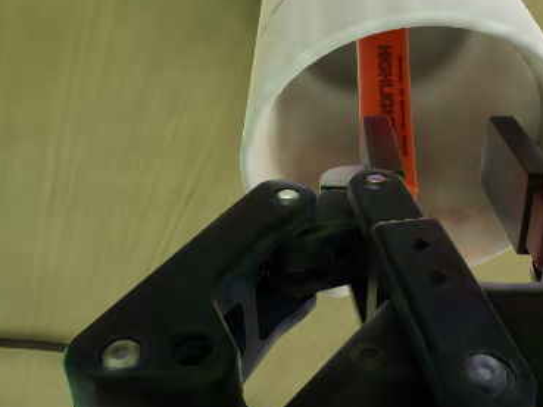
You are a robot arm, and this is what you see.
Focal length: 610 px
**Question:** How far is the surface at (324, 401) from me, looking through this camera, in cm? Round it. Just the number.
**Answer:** 8

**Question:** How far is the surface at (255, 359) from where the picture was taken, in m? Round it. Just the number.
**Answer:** 0.12

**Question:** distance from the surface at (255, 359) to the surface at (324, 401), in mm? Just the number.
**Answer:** 38

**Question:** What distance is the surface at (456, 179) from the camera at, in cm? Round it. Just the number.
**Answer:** 19

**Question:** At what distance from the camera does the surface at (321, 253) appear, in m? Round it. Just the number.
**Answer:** 0.12

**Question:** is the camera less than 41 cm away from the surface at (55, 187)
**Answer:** yes

